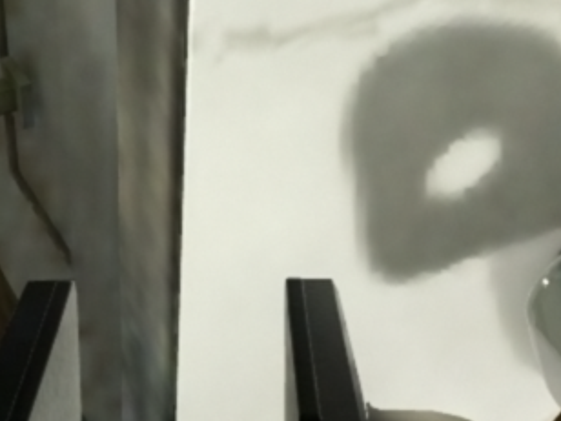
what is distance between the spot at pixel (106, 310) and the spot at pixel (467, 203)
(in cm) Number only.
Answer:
13.6
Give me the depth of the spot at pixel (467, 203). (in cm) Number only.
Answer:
29.3
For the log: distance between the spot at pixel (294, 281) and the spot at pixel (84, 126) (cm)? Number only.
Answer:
21.1
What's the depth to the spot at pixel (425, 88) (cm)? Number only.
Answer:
25.5
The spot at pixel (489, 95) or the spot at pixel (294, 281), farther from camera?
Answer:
spot at pixel (489, 95)
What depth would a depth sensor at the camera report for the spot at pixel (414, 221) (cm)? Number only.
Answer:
28.5
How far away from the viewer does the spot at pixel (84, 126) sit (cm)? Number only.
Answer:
33.7
